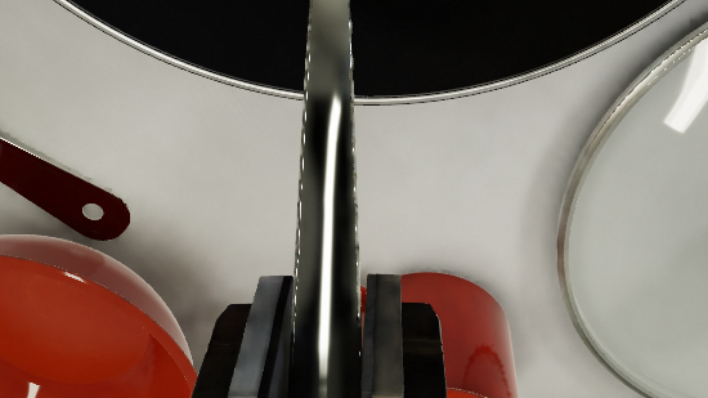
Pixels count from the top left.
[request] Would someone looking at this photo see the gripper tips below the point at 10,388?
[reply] No.
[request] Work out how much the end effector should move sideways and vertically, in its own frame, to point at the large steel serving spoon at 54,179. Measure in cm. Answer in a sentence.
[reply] The gripper should go 13.7 centimeters to the left and 7.3 centimeters down.
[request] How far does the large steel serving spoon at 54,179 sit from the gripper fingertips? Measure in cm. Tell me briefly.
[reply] 25.1 centimeters away.
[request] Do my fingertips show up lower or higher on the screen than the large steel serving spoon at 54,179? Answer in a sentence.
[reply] The fingertips are lower in the camera image.
